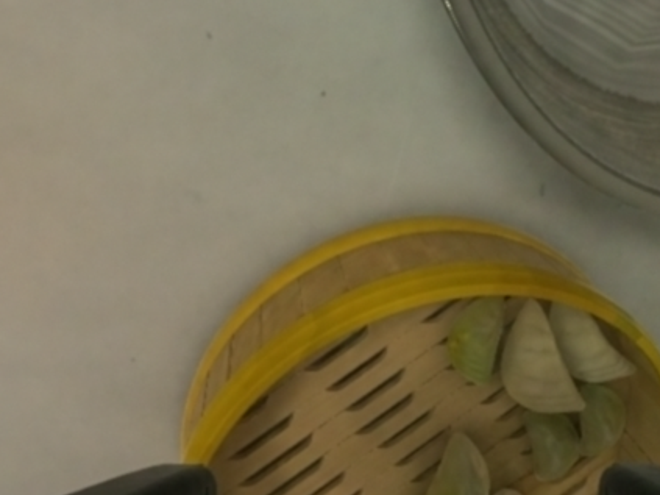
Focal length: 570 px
d(the point at x=167, y=355, the white dumpling at pixel x=535, y=363): 157 millimeters
estimated depth of the white dumpling at pixel x=535, y=363: 230 millimeters
lens-to-point at x=657, y=306 distance: 284 millimeters
straight-line distance the point at x=372, y=102 to the point at x=467, y=105: 41 millimeters
closer to viewer the point at x=167, y=355 vs the point at x=464, y=0: the point at x=464, y=0
the point at x=657, y=306 → the point at x=464, y=0 length: 219 millimeters
